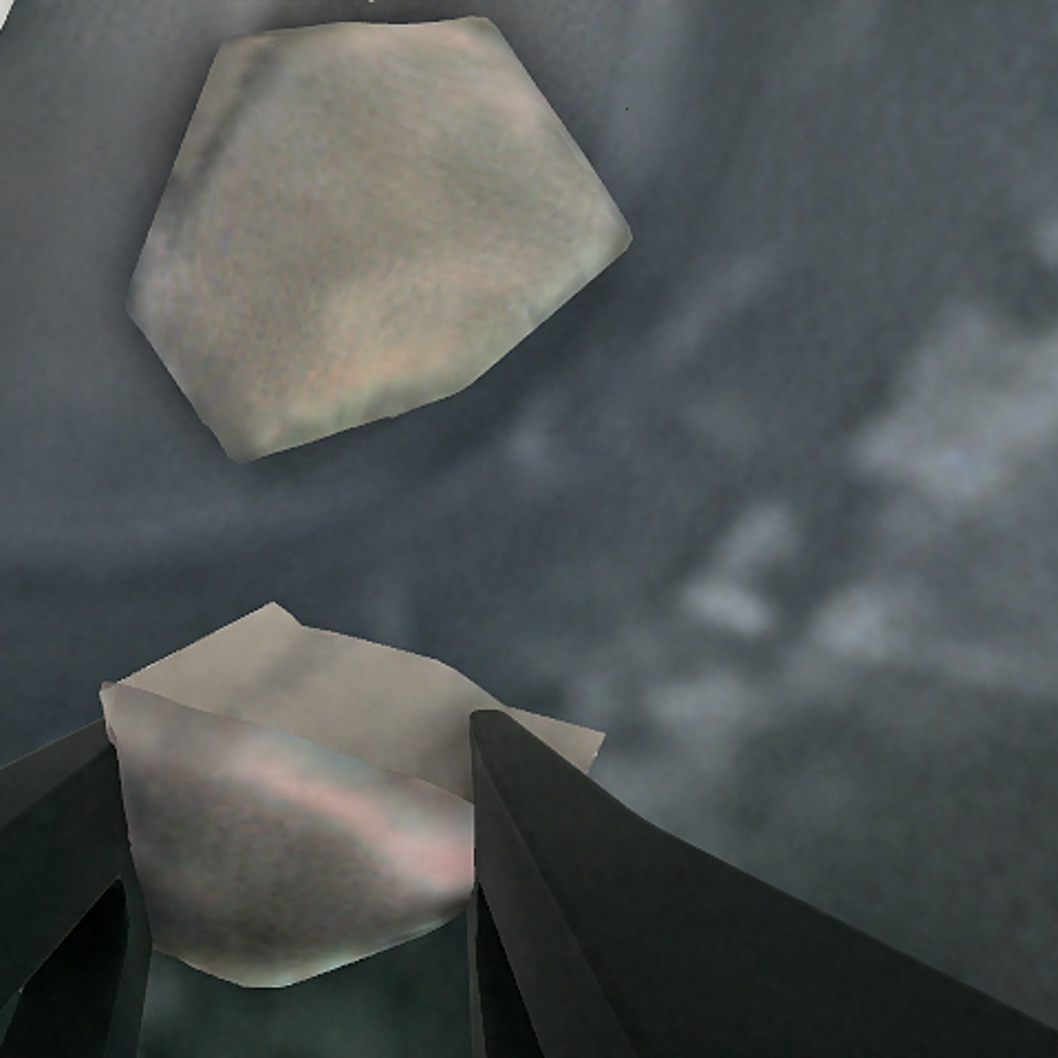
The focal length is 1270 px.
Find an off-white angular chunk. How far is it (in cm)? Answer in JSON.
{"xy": [395, 225], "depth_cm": 12.8}
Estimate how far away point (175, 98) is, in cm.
13.0
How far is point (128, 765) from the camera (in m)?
0.088
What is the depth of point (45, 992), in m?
0.089
